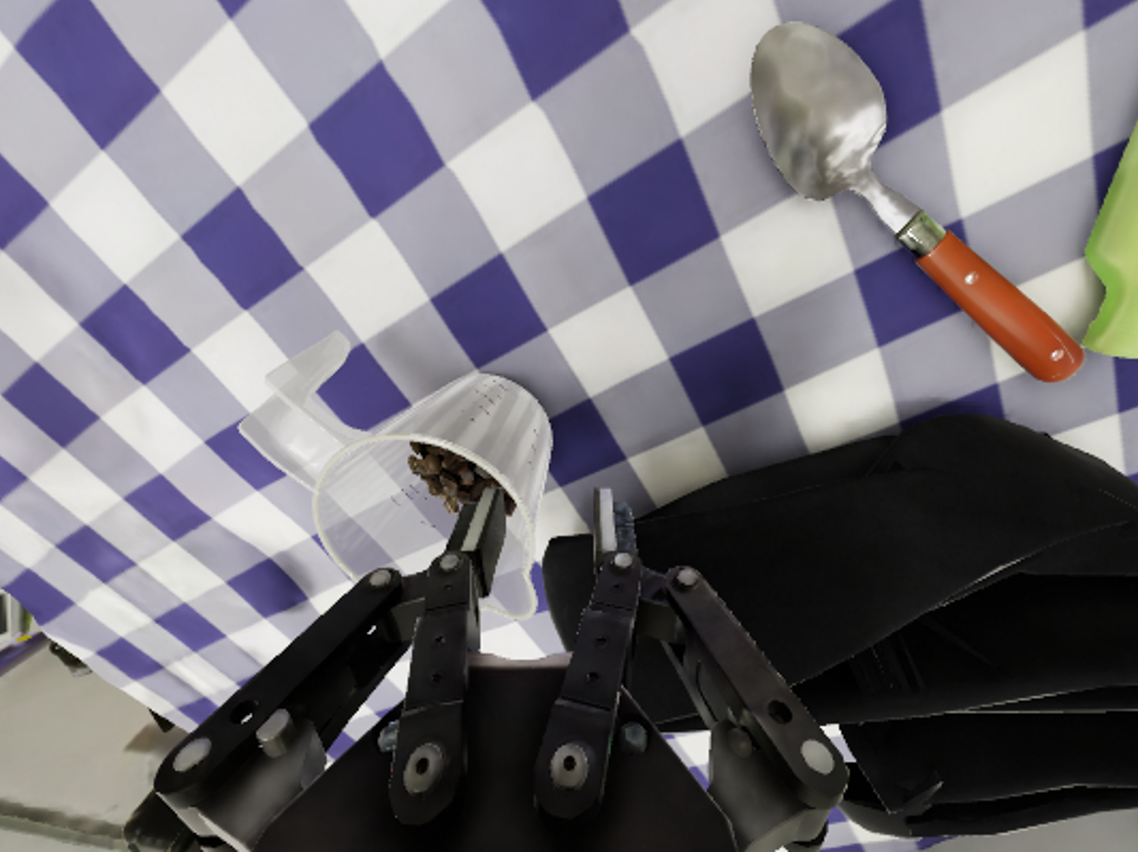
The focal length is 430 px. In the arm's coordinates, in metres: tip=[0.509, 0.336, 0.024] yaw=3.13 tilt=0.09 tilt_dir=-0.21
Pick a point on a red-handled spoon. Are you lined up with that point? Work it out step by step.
Red-handled spoon: at (816, 80)
Going straight down, the gripper lands at: (570, 434)
Gap right in the picture ≈ 0.091 m
Gap up in the picture ≈ 0.150 m
Picture right, in the arm's axes = (cos(yaw), sin(yaw)) = (cos(3.13), sin(3.13)) = (-1.000, 0.012)
Picture up, in the arm's axes = (-sin(yaw), cos(yaw)) = (-0.012, -1.000)
Move = gap right * picture right + gap up * picture up = 0.091 * (-1.000, 0.012) + 0.150 * (-0.012, -1.000) = (-0.093, -0.149) m
Target = tip + move = (0.509, 0.336) + (-0.093, -0.149) = (0.416, 0.187) m
Length of the move = sqrt((-0.093)^2 + (-0.149)^2) = 0.176 m
Lined up (within 0.02 m)? 0.176 >= 0.02, so no
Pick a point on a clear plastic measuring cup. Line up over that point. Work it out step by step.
Clear plastic measuring cup: at (396, 522)
Going straight down, the gripper lands at: (570, 434)
Gap right in the picture ≈ -0.073 m
Gap up in the picture ≈ -0.020 m
Picture right, in the arm's axes = (cos(yaw), sin(yaw)) = (cos(3.13), sin(3.13)) = (-1.000, 0.012)
Picture up, in the arm's axes = (-sin(yaw), cos(yaw)) = (-0.012, -1.000)
Move = gap right * picture right + gap up * picture up = -0.073 * (-1.000, 0.012) + (-0.020) * (-0.012, -1.000) = (0.073, 0.019) m
Target = tip + move = (0.509, 0.336) + (0.073, 0.019) = (0.582, 0.355) m
Length of the move = sqrt(0.073^2 + 0.019^2) = 0.075 m
Already lined up (within 0.02 m)? 0.075 >= 0.02, so no
